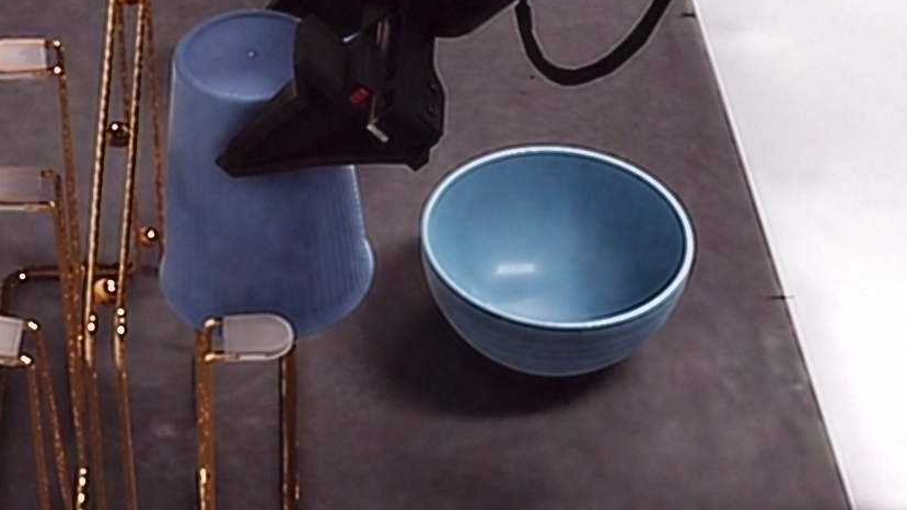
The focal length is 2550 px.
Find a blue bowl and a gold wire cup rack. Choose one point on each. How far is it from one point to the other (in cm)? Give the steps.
Blue bowl: pixel (506, 284), depth: about 116.7 cm
Gold wire cup rack: pixel (251, 339), depth: about 92.8 cm
Offset across the image: about 8.9 cm
Depth offset = 116.7 - 92.8 = 23.9 cm
Distance = sqrt(offset across the image^2 + depth offset^2) = sqrt(8.9^2 + 23.9^2) = 25.5 cm
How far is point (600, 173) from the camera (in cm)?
116.3
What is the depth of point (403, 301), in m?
1.162
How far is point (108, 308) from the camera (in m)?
1.142
